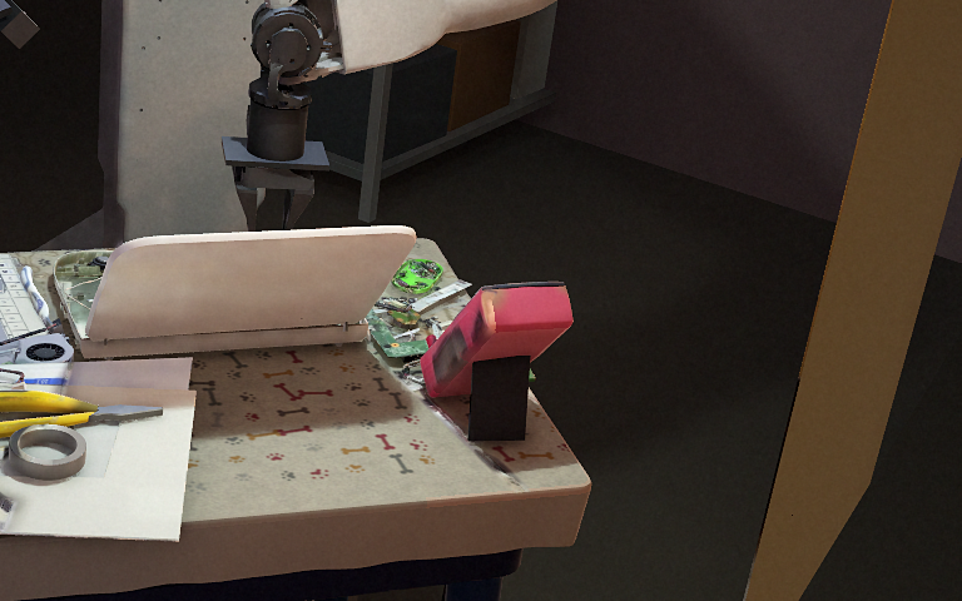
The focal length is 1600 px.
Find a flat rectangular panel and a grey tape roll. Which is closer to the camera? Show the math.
Flat rectangular panel: pixel (103, 377), depth ~ 133.6 cm
Grey tape roll: pixel (21, 463), depth ~ 120.7 cm
Depths: 120.7 < 133.6
Closer: grey tape roll
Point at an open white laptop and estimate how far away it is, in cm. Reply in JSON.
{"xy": [163, 288], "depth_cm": 133.6}
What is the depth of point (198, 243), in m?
1.268
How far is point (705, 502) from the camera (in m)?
2.731
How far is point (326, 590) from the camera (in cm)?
134.0
